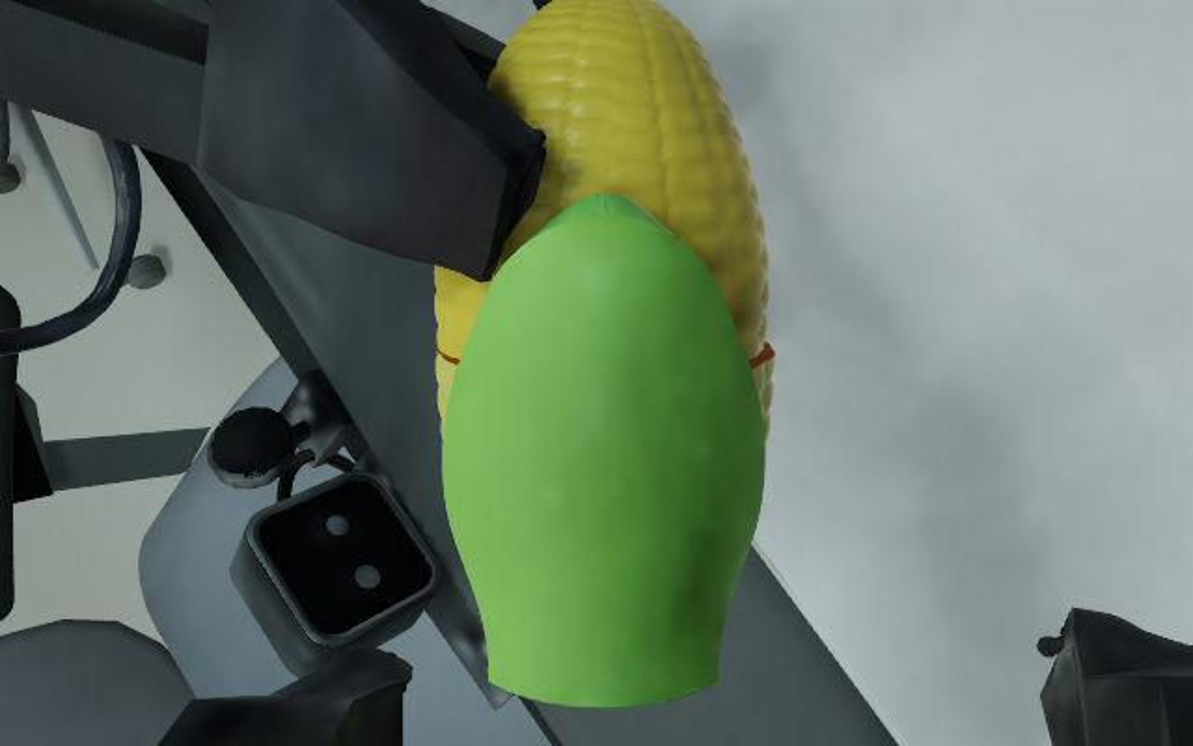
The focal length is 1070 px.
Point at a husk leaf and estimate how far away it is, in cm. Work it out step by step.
Position in the image: (562, 424)
Opposite edges: (442, 450), (766, 450)
Size in pixels = 766 - 442 = 324 px
Physical size ≈ 3.3 cm
Depth = focal length · physical size / size in pixels = 1070 · 3.3 / 324 = 10.9 cm
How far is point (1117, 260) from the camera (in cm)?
19.0
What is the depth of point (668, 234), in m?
0.101
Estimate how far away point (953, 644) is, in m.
0.223
